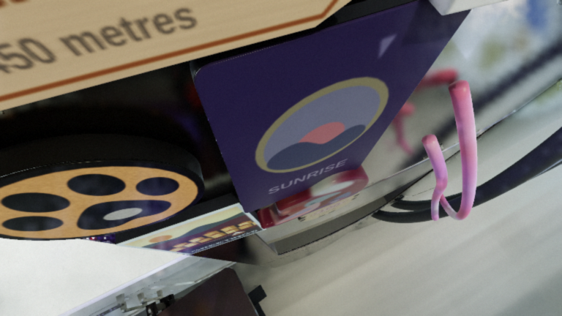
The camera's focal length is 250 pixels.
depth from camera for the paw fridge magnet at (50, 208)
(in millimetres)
Looks like 70 mm.

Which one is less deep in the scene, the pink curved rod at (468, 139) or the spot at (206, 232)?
Looks like the pink curved rod at (468, 139).

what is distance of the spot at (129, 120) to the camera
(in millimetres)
It's 63 mm away.

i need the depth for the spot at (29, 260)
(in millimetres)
Roughly 605 mm.

